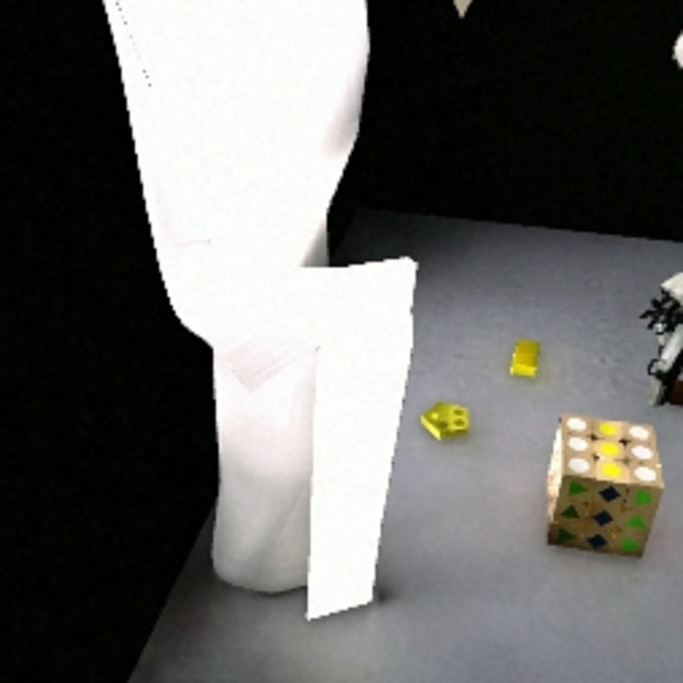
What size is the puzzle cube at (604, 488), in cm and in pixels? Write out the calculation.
Real span ≈ 12.4 cm
Opposite edges: (596, 552), (614, 421)
Span in the image = √((614 - 596)² + (552 - 421)²) = 132 px
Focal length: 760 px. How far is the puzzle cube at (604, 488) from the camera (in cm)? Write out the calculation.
Distance = focal length × real span / span in the image = 760 × 12.4 / 132 = 71.4 cm
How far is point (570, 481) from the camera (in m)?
0.67
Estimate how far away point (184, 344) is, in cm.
75.2
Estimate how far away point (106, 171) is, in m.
0.54
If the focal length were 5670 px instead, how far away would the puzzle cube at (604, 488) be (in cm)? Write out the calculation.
Distance = focal length × real span / span in the image = 5670 × 12.4 / 132 = 532.6 cm
